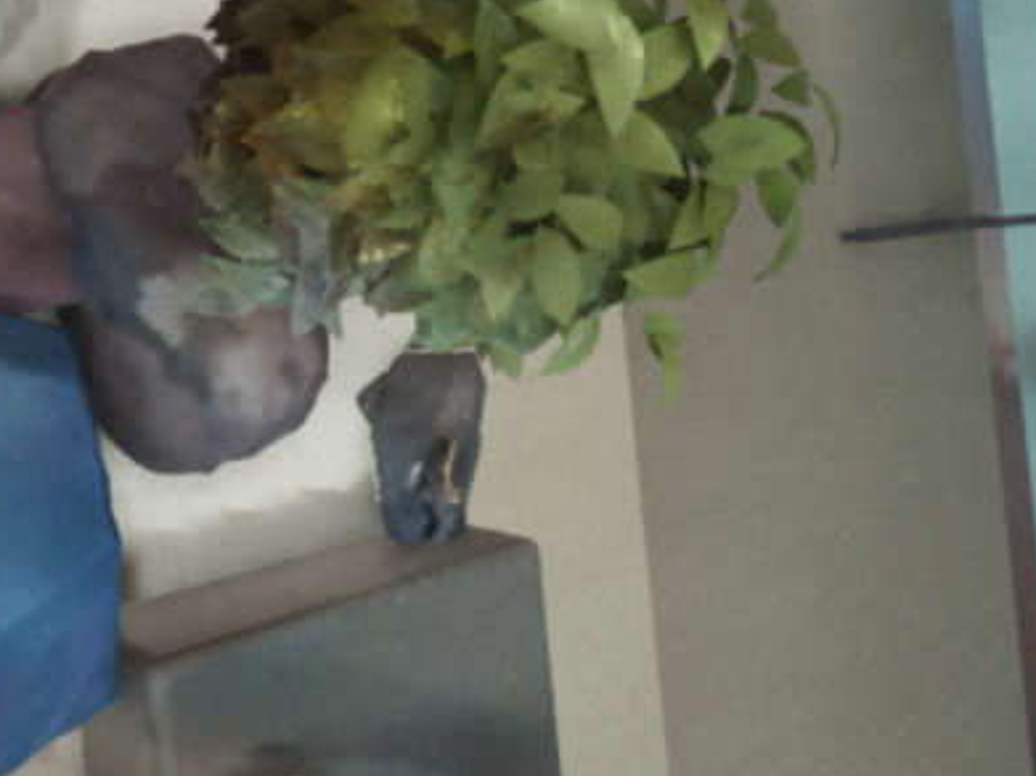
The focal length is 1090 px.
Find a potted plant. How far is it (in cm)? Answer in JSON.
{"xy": [380, 101], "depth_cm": 33.3}
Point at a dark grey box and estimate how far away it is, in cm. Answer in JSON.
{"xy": [388, 652], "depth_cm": 48.1}
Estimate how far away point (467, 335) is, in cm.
43.9
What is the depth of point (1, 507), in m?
0.38
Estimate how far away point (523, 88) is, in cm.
31.1
